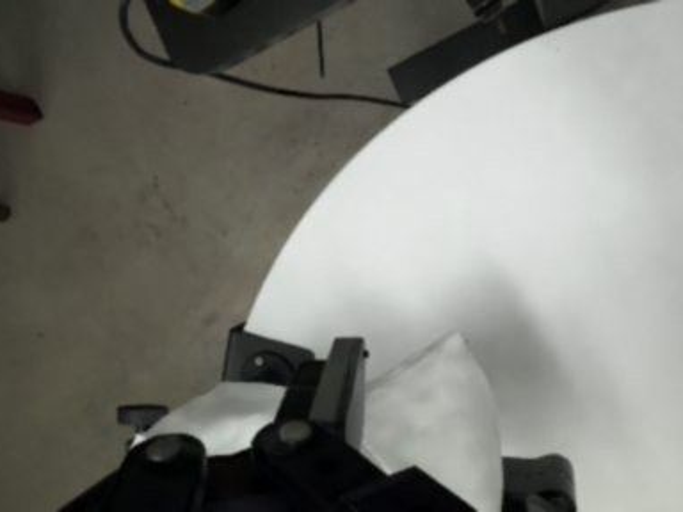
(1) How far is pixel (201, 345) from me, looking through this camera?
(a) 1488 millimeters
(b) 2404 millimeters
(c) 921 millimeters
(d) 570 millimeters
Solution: (a) 1488 millimeters
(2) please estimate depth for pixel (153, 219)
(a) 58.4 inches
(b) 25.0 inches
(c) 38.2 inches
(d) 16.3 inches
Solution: (a) 58.4 inches
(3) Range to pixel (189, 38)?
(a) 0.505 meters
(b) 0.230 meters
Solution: (a) 0.505 meters
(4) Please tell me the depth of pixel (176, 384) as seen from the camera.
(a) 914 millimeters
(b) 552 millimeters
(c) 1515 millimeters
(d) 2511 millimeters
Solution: (c) 1515 millimeters
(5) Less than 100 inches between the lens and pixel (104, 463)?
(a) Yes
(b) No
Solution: (a) Yes
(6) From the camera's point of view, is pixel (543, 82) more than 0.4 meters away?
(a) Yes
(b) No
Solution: (a) Yes
